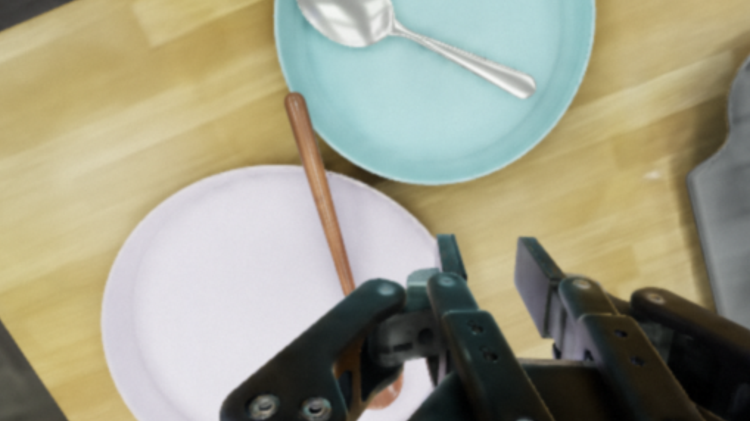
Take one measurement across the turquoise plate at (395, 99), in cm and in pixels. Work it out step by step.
Physical size ~ 18.8 cm
Opposite edges: (274, 15), (595, 15)
Size in pixels = 595 - 274 = 321 px
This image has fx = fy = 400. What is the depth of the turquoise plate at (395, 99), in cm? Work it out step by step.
Depth = focal length * physical size / size in pixels = 400 * 18.8 / 321 = 23.4 cm
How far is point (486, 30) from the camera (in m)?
0.252
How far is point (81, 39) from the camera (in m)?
0.250
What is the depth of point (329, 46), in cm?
25.1
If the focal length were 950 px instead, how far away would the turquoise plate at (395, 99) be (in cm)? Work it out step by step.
Depth = focal length * physical size / size in pixels = 950 * 18.8 / 321 = 55.6 cm
